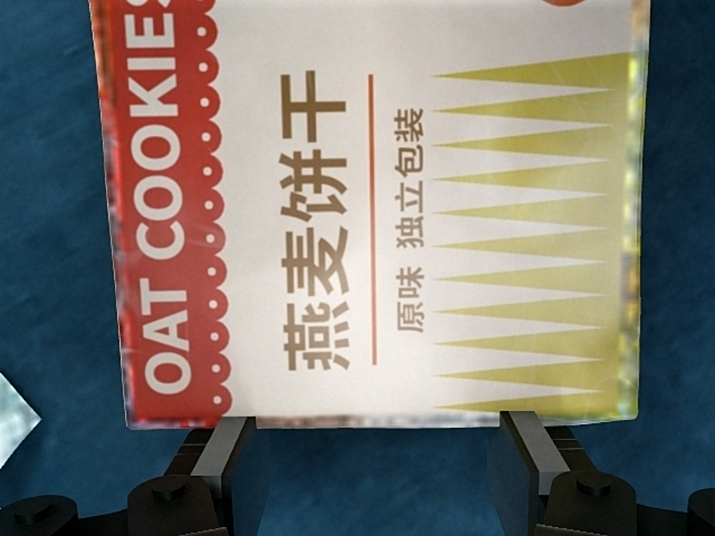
From the camera's point of view, is the spot at (x=167, y=507) or the spot at (x=183, y=87) farther away?
The spot at (x=183, y=87)
Say the depth of the spot at (x=209, y=219).
Approx. 13.6 centimeters
depth from camera for the spot at (x=190, y=446)
Approx. 13.8 centimeters
The spot at (x=353, y=398) is how far from the spot at (x=287, y=1)?
Approx. 7.5 centimeters
